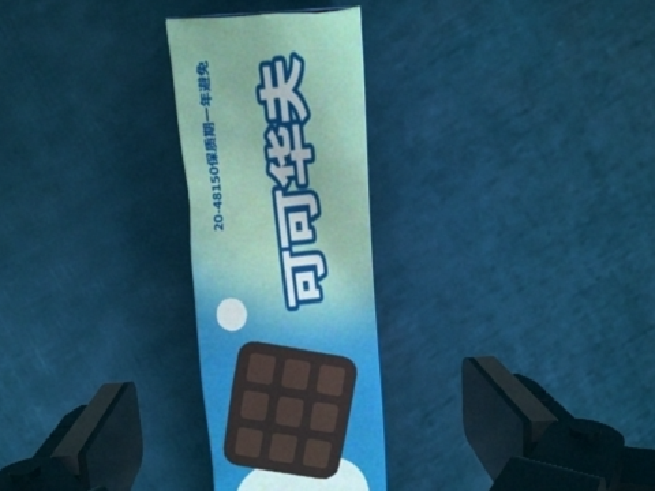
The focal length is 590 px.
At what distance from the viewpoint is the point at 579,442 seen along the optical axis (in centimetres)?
10.3

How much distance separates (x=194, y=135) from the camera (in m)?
0.164

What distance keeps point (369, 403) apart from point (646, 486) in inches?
3.65

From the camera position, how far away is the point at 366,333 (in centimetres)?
17.9

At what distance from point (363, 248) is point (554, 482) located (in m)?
0.099

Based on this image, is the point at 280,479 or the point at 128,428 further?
the point at 280,479

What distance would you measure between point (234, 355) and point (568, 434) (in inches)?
3.91

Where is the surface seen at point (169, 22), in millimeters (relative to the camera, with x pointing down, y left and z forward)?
(-61, 43, 159)

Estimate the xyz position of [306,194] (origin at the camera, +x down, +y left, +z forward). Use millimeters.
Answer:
(-15, 6, 170)

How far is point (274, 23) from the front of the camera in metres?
0.162

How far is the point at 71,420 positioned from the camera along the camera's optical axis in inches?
5.07

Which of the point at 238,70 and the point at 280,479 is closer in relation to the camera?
the point at 238,70

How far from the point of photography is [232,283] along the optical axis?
0.173 metres

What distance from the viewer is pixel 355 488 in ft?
0.614

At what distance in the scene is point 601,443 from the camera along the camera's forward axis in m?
0.102

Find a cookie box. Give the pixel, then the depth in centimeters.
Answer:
(247, 165), 16.7 centimeters

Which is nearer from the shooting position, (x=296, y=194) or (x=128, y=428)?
(x=128, y=428)
